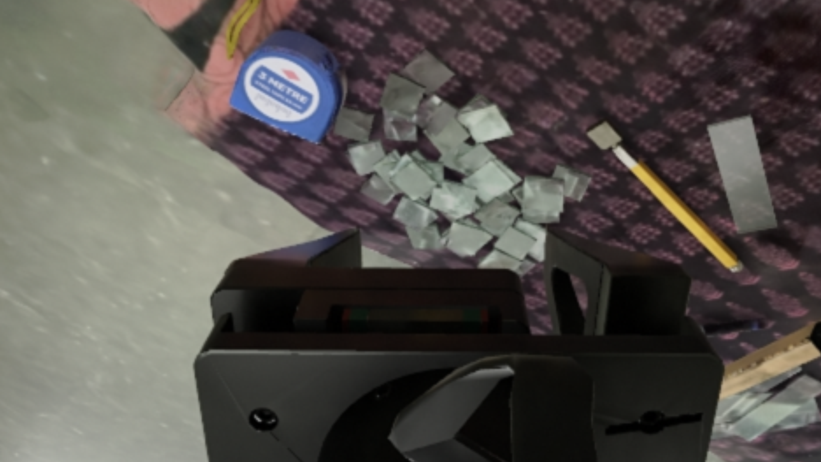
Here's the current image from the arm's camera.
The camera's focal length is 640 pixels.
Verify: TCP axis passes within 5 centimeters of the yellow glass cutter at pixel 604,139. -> no
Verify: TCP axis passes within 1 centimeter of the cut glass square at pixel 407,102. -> no
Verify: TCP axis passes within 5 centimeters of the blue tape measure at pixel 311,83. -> no
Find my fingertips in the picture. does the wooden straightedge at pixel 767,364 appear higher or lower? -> In the picture, the wooden straightedge at pixel 767,364 appears lower than the fingertips.
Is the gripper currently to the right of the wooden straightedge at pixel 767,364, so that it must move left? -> no
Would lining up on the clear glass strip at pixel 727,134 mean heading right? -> yes
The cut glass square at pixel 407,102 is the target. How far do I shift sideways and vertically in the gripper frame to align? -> Aligning the claw with the cut glass square at pixel 407,102 in the tool frame takes 26 millimeters left and 14 millimeters down.
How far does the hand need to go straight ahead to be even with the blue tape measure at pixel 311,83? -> The blue tape measure at pixel 311,83: 216 millimeters.
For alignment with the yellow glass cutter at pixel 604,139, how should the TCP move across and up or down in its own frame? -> It's 108 millimeters right and 33 millimeters down in the gripper's frame.
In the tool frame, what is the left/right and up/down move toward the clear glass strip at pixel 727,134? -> The sideways and vertical offset from the gripper's axis to the clear glass strip at pixel 727,134 is 185 millimeters right and 26 millimeters down.
